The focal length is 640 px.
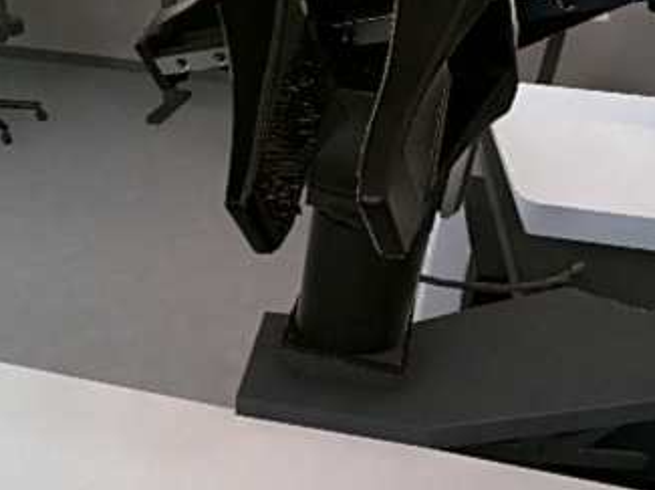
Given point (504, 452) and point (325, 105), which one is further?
point (504, 452)

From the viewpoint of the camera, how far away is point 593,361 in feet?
1.460

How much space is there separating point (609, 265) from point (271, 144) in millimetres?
537

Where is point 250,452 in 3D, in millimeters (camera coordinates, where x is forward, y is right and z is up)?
(357, -44, -119)

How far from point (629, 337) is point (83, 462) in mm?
382

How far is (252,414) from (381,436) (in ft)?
0.257

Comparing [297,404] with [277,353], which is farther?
[277,353]

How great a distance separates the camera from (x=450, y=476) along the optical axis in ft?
1.181

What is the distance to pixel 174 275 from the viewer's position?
197.9 centimetres

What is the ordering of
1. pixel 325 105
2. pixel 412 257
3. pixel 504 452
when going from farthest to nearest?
pixel 504 452 > pixel 412 257 > pixel 325 105

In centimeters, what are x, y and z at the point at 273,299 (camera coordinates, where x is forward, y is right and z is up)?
(191.9, -16.8, -16.8)

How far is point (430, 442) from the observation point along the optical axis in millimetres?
378

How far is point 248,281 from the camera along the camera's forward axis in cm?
199.8

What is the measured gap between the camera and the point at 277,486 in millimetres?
338

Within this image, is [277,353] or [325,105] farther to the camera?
[277,353]

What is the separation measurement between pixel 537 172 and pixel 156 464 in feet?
2.021

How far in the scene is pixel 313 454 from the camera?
1.188 feet

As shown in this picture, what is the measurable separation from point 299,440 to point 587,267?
0.363 meters

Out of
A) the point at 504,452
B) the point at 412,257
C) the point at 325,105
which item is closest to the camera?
the point at 325,105

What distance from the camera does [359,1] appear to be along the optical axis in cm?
20.1

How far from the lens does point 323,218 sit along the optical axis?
36.3 cm

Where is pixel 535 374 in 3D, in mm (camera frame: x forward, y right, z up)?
(427, 136, -86)

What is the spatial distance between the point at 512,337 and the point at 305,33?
33.3 centimetres
